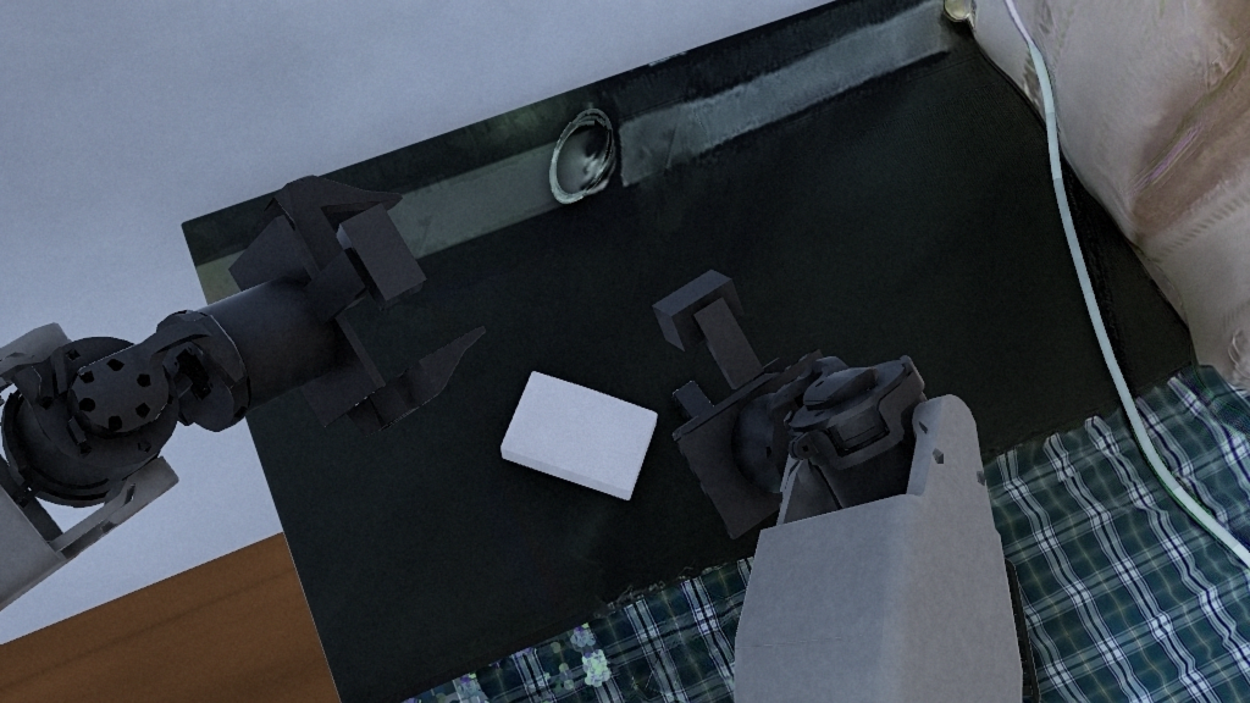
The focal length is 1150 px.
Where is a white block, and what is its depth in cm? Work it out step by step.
Pixel: (599, 438)
Edges: (515, 412), (644, 457)
Size in the image = sqrt((644 - 515)**2 + (457 - 412)**2) = 137 px
Physical size ~ 9.1 cm
Depth = focal length * physical size / size in the image = 1150 * 9.1 / 137 = 76.4 cm
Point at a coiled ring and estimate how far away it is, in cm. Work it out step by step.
Pixel: (607, 126)
Edges: (556, 144), (605, 168)
Size in the image = sqrt((605 - 556)**2 + (168 - 144)**2) = 55 px
Physical size ~ 4.2 cm
Depth = focal length * physical size / size in the image = 1150 * 4.2 / 55 = 87.8 cm
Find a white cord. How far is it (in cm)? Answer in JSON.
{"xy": [1229, 541], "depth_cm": 76.2}
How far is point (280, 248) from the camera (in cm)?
59.5
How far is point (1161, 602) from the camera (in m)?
0.751
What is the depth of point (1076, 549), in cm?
76.4
